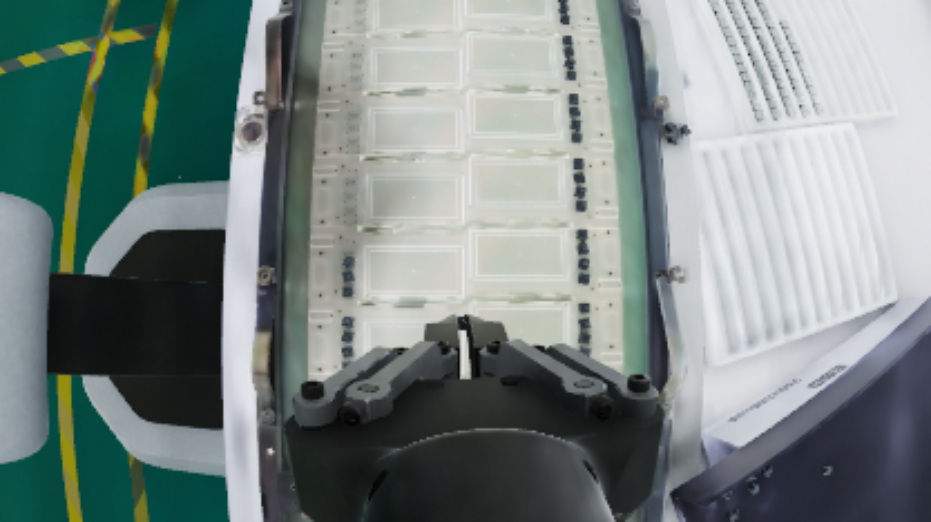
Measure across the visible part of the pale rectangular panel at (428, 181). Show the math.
True size ≈ 18.6 cm
Endpoints: (313, 181), (616, 181)
Size in the image = 616 - 313 = 303 px
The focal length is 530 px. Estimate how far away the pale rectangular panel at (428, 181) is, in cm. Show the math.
Distance = focal length * true size / size in the image = 530 * 18.6 / 303 = 32.5 cm
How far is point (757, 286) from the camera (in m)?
0.353
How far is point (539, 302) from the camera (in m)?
0.303
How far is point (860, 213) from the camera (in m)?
0.352
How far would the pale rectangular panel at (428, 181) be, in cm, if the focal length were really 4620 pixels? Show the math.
Distance = focal length * true size / size in the image = 4620 * 18.6 / 303 = 283.6 cm
